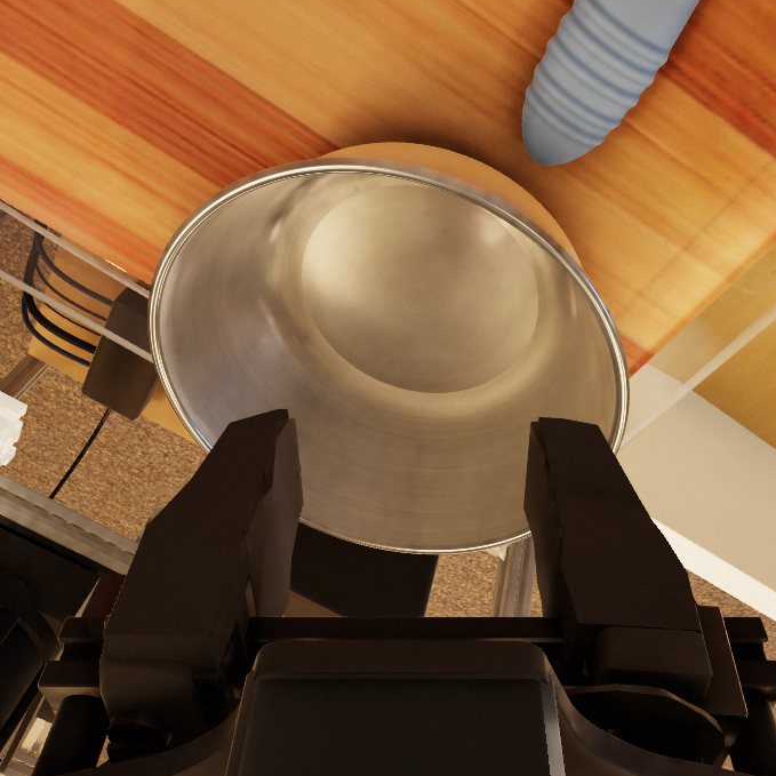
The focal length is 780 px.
Input: pointing line of jaws within 30 millimeters of the blue handled metal spoon
A: No B: Yes
Output: A
Input: how far is the point at (696, 309) off the gripper centerline, left or right?
A: 72 millimeters to the right B: 72 millimeters to the left
Output: A
Input: What forward distance along the gripper's pointing direction separates the fingertips from the blue handled metal spoon?
A: 66 millimeters B: 133 millimeters
Output: A
Input: Should the hand be moved left or right to match up with the point at (641, 191)?
A: right B: left
Output: A
Input: Does the end effector need a leftward or rightward shift to align with the point at (700, 143)?
A: right B: left
Output: A
